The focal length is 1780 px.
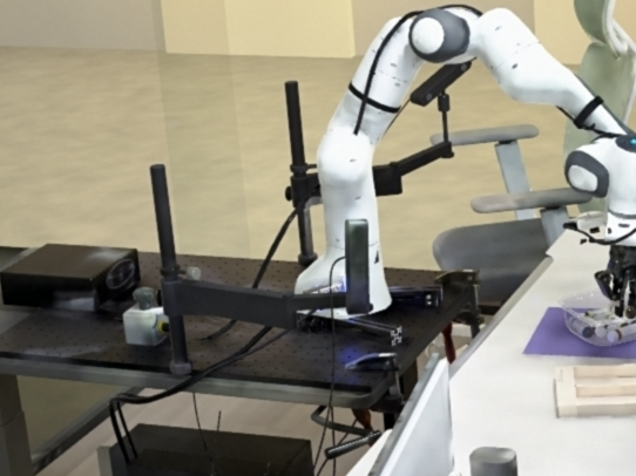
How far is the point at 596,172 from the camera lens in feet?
10.879

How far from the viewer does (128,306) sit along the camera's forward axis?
392.4cm

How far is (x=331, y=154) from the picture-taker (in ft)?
11.543

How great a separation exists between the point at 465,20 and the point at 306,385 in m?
0.764

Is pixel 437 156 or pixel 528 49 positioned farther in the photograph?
pixel 437 156

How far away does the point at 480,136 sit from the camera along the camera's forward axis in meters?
5.271

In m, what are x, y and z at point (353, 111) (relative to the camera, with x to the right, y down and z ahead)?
(0.072, -0.255, 3.611)

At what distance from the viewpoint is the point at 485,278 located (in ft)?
15.962

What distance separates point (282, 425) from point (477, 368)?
1.630m

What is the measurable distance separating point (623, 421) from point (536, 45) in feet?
2.403

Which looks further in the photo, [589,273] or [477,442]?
[589,273]

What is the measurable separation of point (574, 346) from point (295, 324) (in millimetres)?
640

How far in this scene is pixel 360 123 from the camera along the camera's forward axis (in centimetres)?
355.8

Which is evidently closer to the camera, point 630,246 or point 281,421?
point 630,246

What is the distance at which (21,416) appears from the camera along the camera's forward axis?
13.826 ft

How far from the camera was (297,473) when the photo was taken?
3.855m

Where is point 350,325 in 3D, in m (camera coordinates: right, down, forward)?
(0.066, 0.179, 3.639)

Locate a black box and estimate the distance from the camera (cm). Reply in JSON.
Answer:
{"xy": [117, 269], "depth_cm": 398.2}
